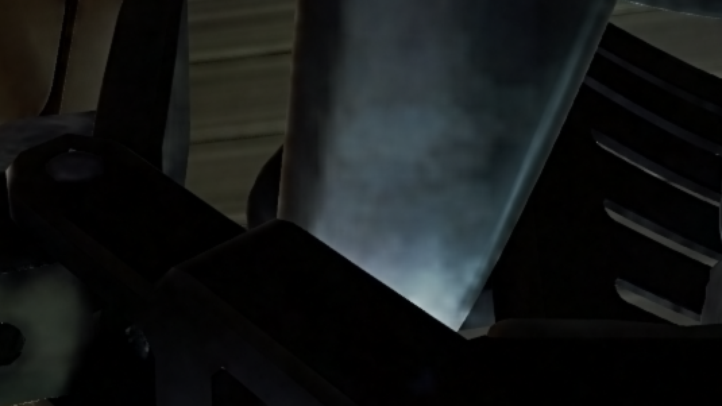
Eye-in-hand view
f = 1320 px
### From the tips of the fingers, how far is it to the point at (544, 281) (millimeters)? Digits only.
194

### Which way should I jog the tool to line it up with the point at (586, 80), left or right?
right

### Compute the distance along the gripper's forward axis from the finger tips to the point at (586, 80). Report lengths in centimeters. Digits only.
21.9

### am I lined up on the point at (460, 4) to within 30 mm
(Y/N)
Y

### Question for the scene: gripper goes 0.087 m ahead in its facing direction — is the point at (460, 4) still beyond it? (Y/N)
N

